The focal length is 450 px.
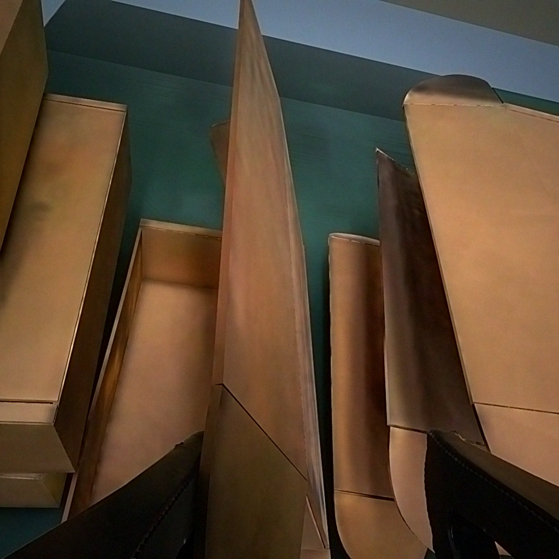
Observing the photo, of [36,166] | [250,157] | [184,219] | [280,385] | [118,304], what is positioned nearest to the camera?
[280,385]

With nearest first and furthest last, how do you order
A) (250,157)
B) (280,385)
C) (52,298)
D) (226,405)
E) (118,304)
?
1. (226,405)
2. (280,385)
3. (250,157)
4. (52,298)
5. (118,304)

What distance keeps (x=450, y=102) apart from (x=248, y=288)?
207 mm

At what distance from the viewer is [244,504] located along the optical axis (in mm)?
73

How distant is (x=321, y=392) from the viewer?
1.003 feet

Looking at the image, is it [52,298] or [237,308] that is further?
[52,298]

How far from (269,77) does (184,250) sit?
0.459ft

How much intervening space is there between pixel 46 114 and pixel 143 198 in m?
0.156

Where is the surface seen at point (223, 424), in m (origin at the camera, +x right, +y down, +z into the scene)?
(-0.008, 0.022, 0.067)

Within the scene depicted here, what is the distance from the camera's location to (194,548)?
6.1 centimetres

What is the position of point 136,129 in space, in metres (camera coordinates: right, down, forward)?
(-0.146, -0.154, 0.457)

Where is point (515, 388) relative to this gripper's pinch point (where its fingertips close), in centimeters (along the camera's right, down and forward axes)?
(5.9, -0.3, 4.3)

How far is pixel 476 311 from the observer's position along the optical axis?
145mm

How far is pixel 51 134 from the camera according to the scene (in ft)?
0.747

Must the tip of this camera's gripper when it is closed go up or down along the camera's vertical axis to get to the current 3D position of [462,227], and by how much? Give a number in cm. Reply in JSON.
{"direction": "up", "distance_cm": 5.5}

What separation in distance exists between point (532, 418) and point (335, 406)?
0.128 m

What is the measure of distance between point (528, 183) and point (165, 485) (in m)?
0.198

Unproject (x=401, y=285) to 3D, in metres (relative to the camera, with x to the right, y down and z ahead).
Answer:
(0.060, 0.003, 0.222)

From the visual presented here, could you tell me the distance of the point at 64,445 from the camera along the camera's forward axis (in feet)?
0.531

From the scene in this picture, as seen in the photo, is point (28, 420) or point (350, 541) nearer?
point (28, 420)

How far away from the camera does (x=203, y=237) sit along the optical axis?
29.4 centimetres

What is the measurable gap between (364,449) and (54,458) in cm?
14.3

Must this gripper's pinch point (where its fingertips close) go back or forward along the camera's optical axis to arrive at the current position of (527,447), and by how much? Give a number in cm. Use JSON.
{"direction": "forward", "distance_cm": 3.4}

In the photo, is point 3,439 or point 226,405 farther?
point 3,439

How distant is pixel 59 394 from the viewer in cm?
15.0

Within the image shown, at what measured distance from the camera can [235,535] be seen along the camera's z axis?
0.069 m

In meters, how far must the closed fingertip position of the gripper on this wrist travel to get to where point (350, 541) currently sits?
0.164
